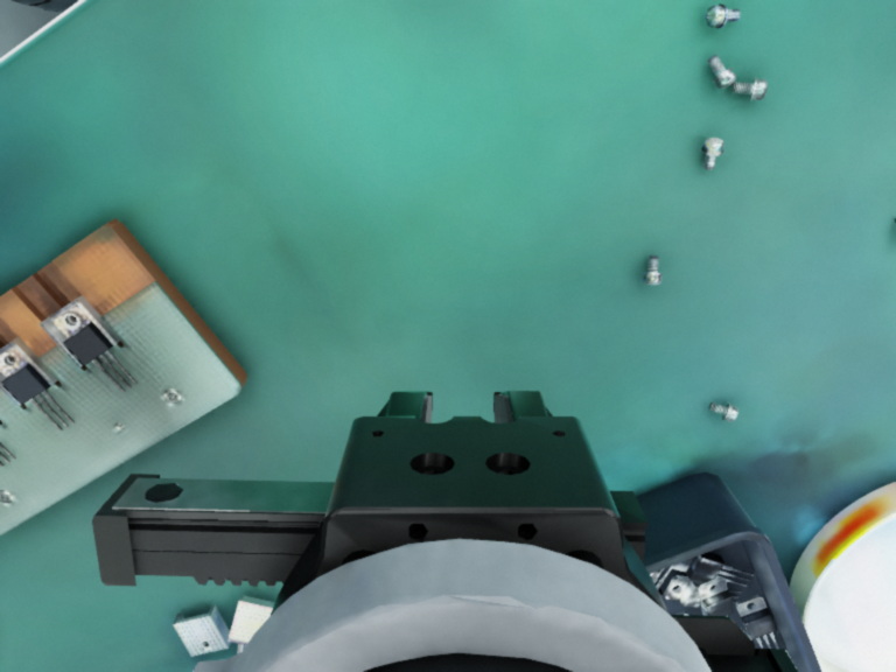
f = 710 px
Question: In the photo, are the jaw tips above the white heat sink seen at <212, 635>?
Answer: yes

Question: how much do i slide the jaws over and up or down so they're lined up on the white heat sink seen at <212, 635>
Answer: 0.089 m to the left, 0.111 m down

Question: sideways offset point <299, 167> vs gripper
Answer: 0.044 m to the left

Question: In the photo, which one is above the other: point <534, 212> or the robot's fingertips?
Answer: point <534, 212>

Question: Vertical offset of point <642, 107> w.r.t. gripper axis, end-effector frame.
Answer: 0.074 m up

